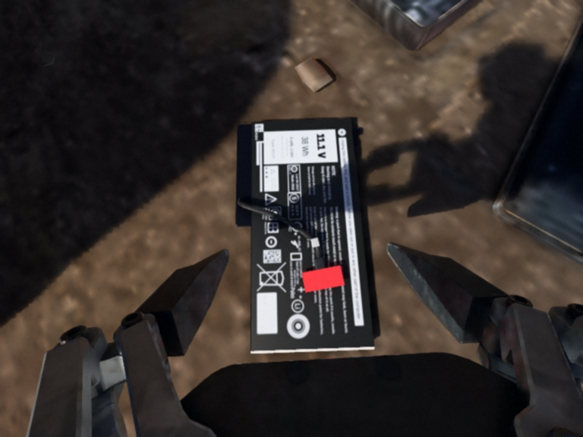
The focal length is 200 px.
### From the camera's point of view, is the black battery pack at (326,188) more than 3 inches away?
yep

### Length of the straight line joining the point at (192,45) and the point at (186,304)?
approx 23.7 centimetres

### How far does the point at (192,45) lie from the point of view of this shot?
Roughly 19.1 centimetres from the viewpoint.

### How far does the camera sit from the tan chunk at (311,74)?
It's about 17.5 centimetres away.

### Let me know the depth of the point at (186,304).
7.4 centimetres.

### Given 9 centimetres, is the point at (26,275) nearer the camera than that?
nope

